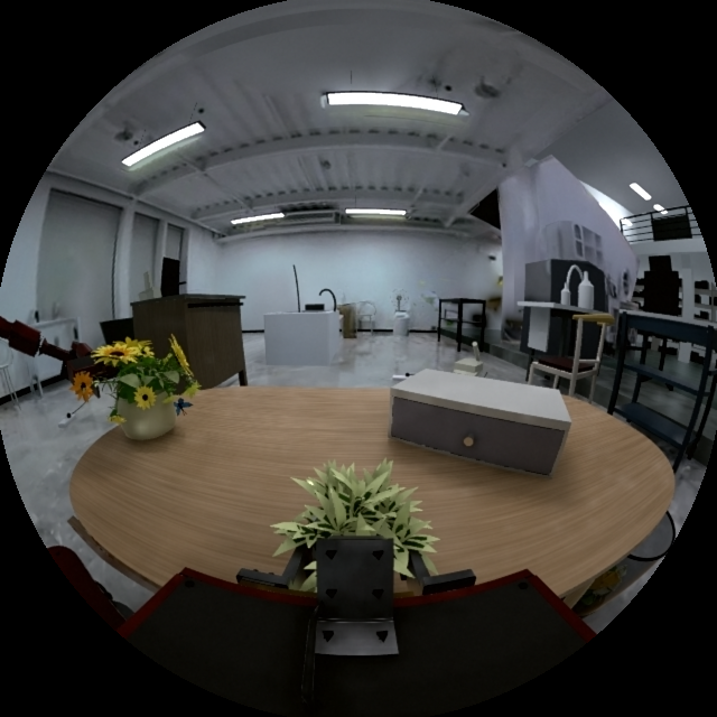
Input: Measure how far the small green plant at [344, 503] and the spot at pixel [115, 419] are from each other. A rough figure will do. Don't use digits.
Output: thirty-three centimetres
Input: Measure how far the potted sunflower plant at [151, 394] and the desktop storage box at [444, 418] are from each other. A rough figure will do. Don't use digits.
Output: forty centimetres
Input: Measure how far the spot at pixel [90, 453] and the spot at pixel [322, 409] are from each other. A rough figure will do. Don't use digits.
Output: forty-four centimetres
